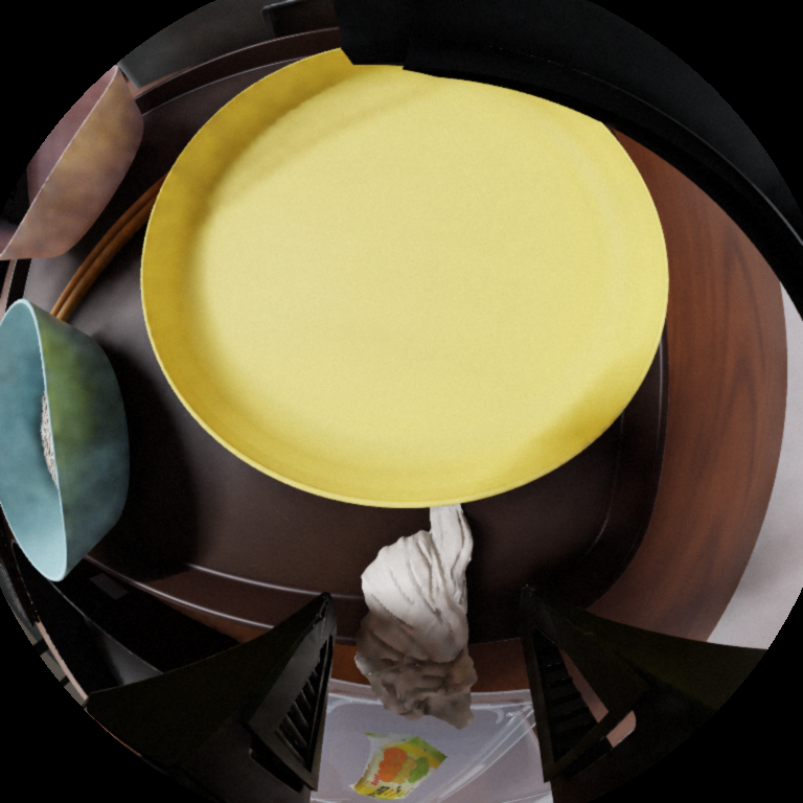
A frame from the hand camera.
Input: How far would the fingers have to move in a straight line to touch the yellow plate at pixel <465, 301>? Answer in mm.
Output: Distance from the claw tips to the yellow plate at pixel <465, 301> is estimated at 98 mm.
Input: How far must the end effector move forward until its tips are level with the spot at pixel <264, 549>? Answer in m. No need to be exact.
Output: The approach depth from the fingertips to the spot at pixel <264, 549> is about 0.02 m.
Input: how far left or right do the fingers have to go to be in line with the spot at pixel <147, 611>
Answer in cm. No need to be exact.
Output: The arm's lateral step to align the jaws with the spot at pixel <147, 611> is 13 cm to the left.
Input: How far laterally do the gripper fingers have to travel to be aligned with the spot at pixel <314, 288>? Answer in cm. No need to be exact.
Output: The sideways correction needed to align the end effector with the spot at pixel <314, 288> is 4 cm to the left.
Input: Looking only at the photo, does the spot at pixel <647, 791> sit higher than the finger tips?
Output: No.
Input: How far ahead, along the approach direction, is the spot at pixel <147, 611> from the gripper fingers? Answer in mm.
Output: For the fingertips to be even with the spot at pixel <147, 611>, the arm must advance 7 mm.
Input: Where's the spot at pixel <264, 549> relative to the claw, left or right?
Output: With the gripper as reference, the spot at pixel <264, 549> sits to the left.
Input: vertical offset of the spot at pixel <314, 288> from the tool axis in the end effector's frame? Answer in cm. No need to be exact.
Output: The gripper's vertical error to the spot at pixel <314, 288>, expressed in its own frame, is 10 cm up.
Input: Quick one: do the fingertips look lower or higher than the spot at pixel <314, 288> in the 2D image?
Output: In the 2D image, the fingertips appear lower than the spot at pixel <314, 288>.
